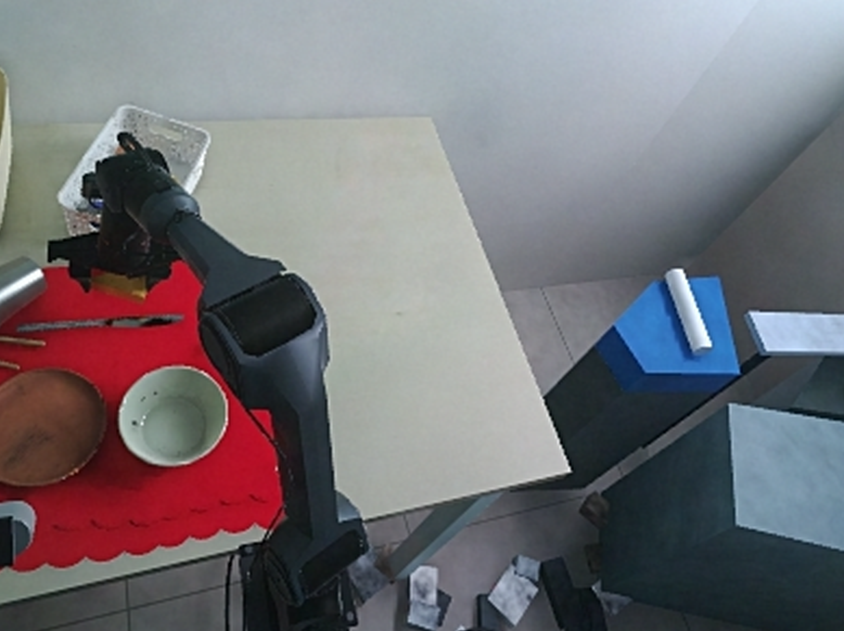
Let me check the distance from the white cylinder at (704,343) to the silver metal cup at (29,282). [centimeters] Answer: Approximately 111.5 cm.
Depth to the silver knife, please. [centimeters] Answer: Approximately 99.7 cm.
I'm curious how wide the bowl is. [centimeters] Answer: Approximately 13.0 cm.
